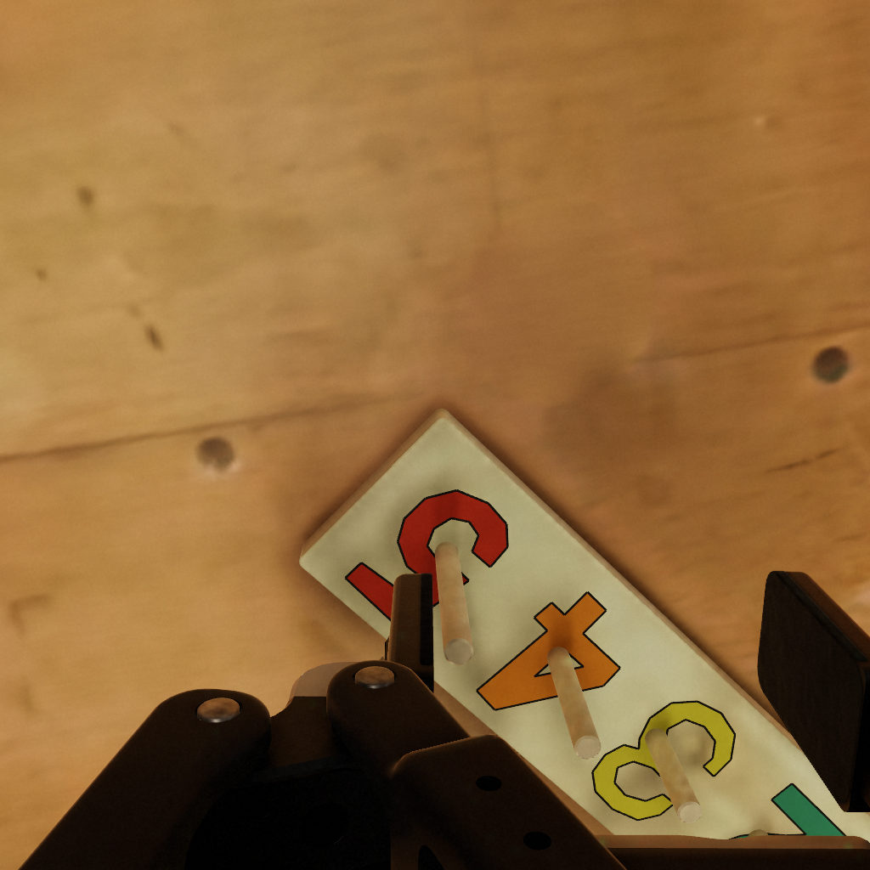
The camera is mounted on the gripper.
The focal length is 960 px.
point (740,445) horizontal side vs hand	Right
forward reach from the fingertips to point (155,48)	3.1 inches
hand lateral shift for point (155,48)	Left 3.6 inches
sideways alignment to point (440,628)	Left 1.0 inches
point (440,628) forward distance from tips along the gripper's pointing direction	2.8 inches
